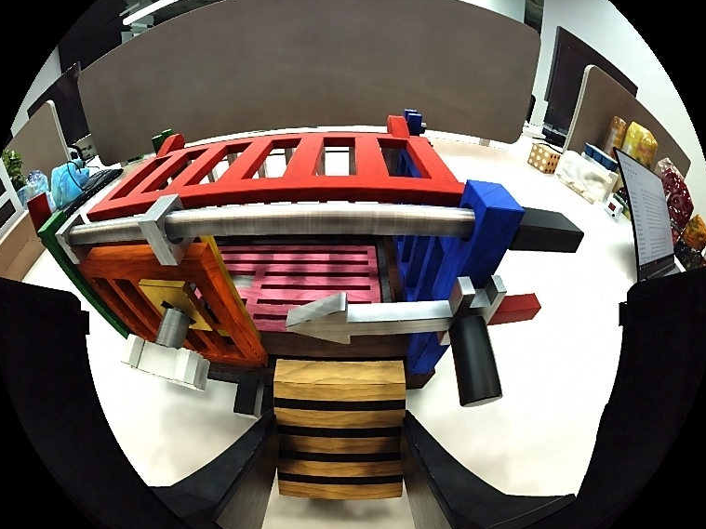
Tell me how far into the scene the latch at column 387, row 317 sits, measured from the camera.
7.4 centimetres
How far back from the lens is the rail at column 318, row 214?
6.0 centimetres
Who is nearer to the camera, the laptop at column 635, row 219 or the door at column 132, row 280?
the door
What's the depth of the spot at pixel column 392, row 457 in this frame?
8.6 centimetres
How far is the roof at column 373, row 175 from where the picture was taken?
9.1 centimetres
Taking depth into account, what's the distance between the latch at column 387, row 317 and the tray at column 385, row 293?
10.6 centimetres
